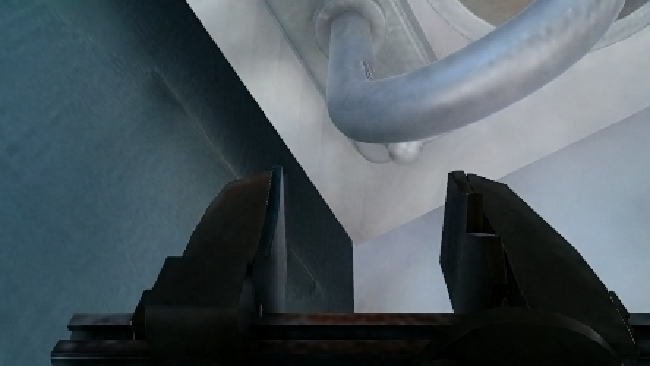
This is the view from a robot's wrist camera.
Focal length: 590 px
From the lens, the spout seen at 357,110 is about 167mm away.
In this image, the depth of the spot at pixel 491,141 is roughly 329mm.
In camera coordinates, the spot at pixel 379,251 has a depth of 347mm.
